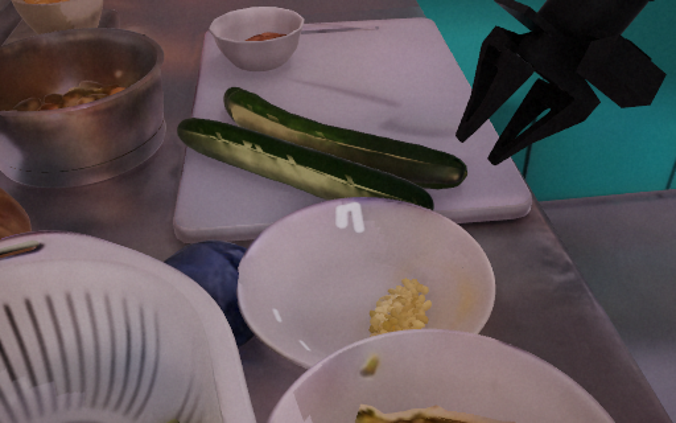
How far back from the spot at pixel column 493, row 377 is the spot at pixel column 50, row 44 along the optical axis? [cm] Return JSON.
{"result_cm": 36.0}
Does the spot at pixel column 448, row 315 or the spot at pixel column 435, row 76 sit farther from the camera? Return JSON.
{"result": "spot at pixel column 435, row 76"}
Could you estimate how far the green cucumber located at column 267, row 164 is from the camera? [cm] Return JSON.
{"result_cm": 60.3}
